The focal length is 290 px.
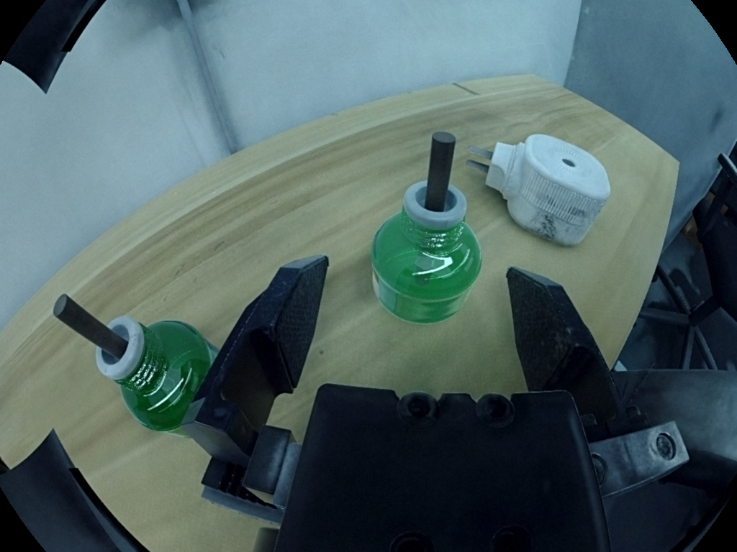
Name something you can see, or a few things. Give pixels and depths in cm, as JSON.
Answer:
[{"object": "white mosquito repellent heater", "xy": [537, 180], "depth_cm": 12.7}, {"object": "green liquid bottle", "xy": [417, 255], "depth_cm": 10.0}]

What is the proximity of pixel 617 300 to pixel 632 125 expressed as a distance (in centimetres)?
68.0

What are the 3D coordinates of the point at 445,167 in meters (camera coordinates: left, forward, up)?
(-0.022, 0.079, 0.032)

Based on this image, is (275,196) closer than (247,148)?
Yes

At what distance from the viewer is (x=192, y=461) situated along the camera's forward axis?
0.089 metres

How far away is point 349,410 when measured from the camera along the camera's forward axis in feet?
0.104

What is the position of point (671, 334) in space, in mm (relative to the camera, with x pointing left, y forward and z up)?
(-1222, 709, -237)

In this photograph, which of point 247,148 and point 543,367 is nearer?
point 543,367

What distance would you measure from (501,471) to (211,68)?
0.895ft

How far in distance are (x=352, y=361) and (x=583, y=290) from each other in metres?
0.126

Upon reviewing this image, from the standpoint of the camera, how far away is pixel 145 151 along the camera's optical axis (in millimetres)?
177

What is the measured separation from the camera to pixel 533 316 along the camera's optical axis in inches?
3.15

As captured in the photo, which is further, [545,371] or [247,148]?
[247,148]

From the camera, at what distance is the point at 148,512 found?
0.236 feet

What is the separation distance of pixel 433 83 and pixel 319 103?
0.160m

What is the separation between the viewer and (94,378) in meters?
0.107

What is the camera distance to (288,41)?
0.615 ft

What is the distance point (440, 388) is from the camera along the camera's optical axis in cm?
10.7
